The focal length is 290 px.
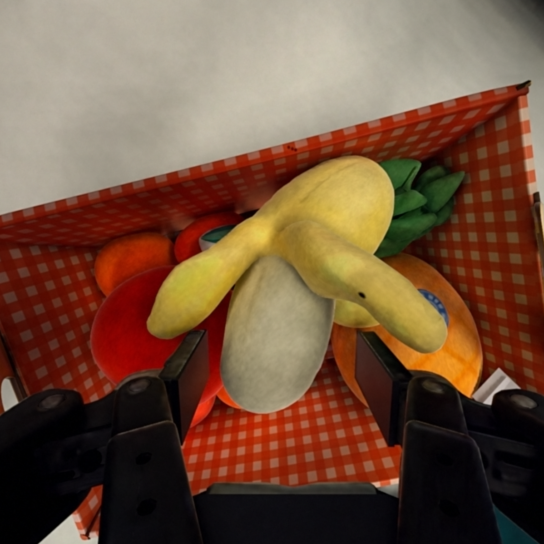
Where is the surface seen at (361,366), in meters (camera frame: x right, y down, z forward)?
(0.034, 0.036, 0.113)

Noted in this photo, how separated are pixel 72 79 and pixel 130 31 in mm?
54

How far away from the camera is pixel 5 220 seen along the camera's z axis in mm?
135

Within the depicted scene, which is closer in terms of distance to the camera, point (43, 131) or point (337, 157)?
point (337, 157)

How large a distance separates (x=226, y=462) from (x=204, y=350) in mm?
111

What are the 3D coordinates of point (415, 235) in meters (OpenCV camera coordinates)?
(0.084, -0.021, 0.171)

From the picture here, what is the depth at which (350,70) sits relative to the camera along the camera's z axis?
0.206m

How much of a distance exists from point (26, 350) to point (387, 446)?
202mm

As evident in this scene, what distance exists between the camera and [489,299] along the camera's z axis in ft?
0.536

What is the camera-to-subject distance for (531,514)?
0.219 feet

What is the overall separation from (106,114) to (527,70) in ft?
0.997

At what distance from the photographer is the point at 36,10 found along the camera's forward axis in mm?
201

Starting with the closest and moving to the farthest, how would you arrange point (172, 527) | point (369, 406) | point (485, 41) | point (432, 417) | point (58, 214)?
point (172, 527)
point (432, 417)
point (369, 406)
point (58, 214)
point (485, 41)

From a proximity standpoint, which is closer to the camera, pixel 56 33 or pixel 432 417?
pixel 432 417

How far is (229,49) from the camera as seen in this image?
205mm

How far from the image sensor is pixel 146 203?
14.5cm

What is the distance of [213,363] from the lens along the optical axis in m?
0.150
